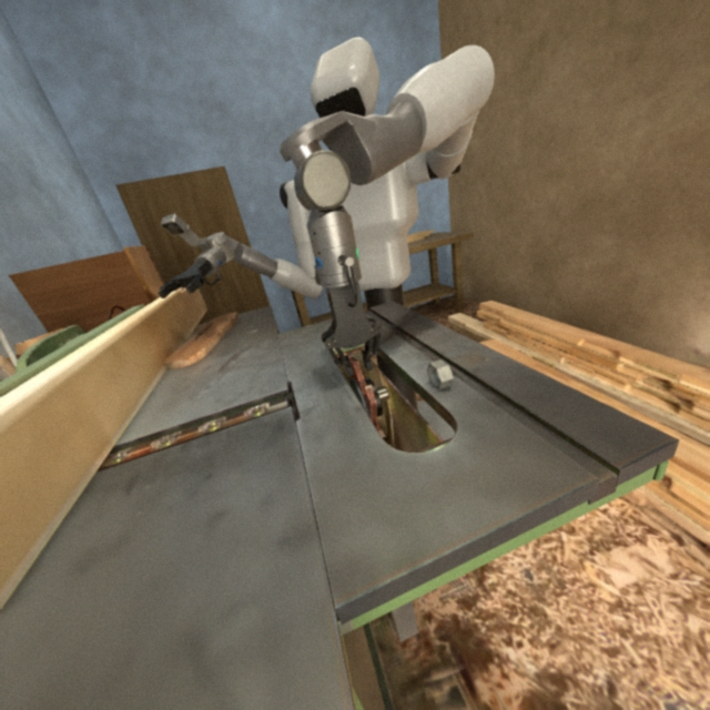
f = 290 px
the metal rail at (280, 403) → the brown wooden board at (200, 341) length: 17.7 inches
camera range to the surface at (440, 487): 10.5 inches
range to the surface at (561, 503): 9.5 inches
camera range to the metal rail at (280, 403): 18.1 inches
